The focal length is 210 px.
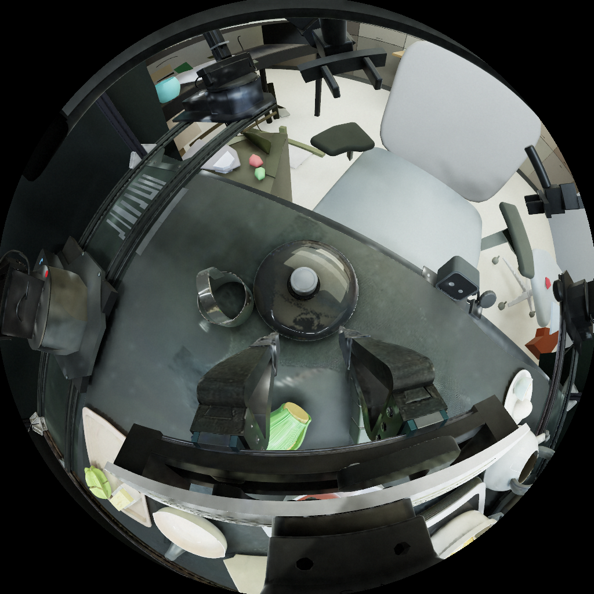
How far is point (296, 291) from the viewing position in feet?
0.65

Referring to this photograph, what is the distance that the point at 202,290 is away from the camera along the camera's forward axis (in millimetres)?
154

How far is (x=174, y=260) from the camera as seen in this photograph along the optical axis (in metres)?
0.24

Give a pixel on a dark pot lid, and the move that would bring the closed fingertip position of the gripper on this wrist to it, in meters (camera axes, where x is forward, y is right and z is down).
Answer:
(297,296), offset (0.060, -0.007, -0.028)

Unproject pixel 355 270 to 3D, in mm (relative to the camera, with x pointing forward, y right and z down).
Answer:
(231, 68, -31)

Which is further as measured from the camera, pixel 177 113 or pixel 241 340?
pixel 177 113

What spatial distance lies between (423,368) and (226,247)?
0.783 ft

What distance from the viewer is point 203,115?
0.963ft

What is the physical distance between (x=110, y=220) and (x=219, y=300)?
1.052ft

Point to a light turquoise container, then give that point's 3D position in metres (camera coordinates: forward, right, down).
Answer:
(171, 98), at (0.391, -0.445, -0.704)

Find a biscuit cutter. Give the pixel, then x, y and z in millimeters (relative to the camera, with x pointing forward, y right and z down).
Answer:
(212, 307), at (159, -69, 9)

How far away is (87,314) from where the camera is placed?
19.2cm

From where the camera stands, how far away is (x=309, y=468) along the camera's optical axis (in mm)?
46

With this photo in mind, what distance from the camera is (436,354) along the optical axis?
0.20 m

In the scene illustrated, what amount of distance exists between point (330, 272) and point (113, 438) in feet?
1.35

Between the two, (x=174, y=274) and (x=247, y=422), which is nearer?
(x=247, y=422)

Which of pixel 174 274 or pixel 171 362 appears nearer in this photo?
pixel 171 362

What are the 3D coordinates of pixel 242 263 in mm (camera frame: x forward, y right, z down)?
(236, -64, -40)

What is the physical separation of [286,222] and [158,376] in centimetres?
25.5

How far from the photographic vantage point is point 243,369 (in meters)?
0.08
